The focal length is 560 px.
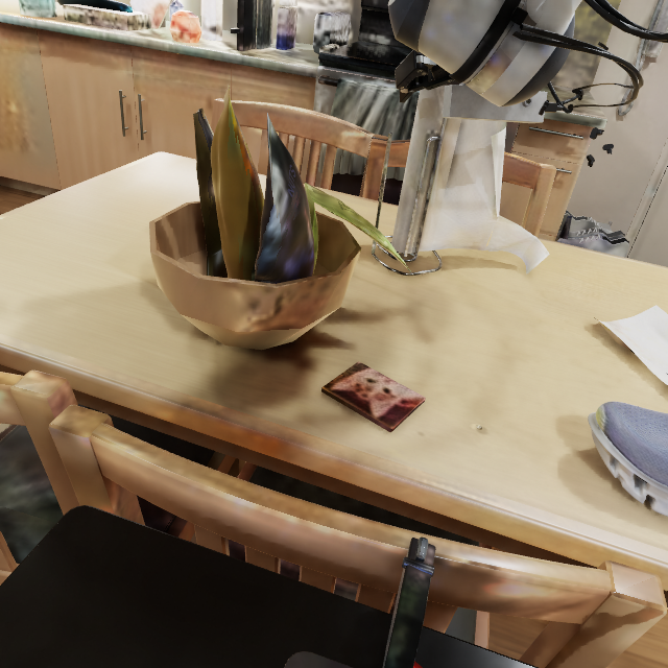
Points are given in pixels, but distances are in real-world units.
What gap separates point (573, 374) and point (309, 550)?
49.5cm

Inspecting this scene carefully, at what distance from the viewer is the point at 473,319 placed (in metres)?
0.823

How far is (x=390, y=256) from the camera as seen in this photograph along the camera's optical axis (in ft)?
3.169

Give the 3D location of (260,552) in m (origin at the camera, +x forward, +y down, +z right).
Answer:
(0.414, 0.162, -0.054)

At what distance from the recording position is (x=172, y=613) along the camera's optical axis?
324 mm

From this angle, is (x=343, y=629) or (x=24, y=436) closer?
(x=343, y=629)

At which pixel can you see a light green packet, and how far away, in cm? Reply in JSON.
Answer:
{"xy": [337, 205], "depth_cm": 68.1}

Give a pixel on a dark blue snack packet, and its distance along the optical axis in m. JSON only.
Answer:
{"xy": [290, 215], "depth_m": 0.550}

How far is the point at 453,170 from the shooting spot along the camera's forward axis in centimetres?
90.9

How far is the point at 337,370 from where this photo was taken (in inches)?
26.87

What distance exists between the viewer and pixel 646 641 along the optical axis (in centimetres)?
125.5

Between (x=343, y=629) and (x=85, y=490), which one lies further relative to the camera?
(x=85, y=490)

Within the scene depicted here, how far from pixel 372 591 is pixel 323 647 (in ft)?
0.305

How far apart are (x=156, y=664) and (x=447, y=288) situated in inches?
27.70

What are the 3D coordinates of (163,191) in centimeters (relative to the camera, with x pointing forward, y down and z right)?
(110.3, -28.0, -33.5)

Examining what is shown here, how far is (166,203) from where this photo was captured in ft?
3.465

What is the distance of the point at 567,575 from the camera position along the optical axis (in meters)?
0.358

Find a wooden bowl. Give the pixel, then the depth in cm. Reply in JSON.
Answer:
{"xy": [237, 321], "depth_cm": 61.6}

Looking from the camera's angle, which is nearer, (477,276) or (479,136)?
(479,136)

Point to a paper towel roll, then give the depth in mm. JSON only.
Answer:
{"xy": [461, 183], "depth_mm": 914}

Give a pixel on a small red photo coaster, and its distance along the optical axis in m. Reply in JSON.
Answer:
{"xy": [360, 388], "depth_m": 0.647}

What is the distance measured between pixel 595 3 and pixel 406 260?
0.557 meters
